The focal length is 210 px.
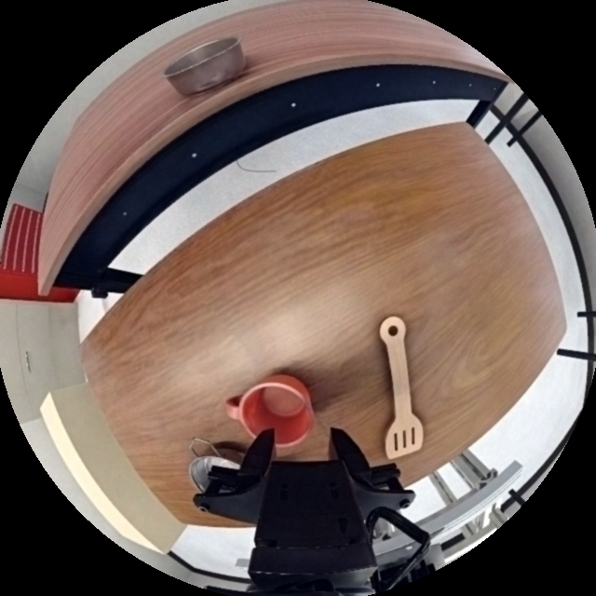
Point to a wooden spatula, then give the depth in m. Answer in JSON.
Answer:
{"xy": [400, 423], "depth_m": 0.163}

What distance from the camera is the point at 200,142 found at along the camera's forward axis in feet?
0.819

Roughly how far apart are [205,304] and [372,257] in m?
0.169

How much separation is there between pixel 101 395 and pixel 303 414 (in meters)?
0.343

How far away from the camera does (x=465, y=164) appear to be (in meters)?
0.176

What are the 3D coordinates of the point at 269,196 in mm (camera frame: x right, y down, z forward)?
(-29, -104, 198)

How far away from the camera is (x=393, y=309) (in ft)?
0.590

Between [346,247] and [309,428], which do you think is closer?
[309,428]

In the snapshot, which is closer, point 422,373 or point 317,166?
point 422,373

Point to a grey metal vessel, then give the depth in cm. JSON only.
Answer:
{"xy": [200, 79], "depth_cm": 14.5}

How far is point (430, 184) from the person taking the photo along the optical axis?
0.181m

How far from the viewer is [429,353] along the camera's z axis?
173mm

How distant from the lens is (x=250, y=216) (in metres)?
0.199

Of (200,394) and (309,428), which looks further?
(200,394)

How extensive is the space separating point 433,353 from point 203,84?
42.7cm

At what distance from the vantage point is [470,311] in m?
0.170

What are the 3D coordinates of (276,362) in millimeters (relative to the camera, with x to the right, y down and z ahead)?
(-20, 60, 189)

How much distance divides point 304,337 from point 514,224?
0.319 m

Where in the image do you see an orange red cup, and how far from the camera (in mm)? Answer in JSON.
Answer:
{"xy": [262, 407], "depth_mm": 180}

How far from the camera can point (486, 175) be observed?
0.172m
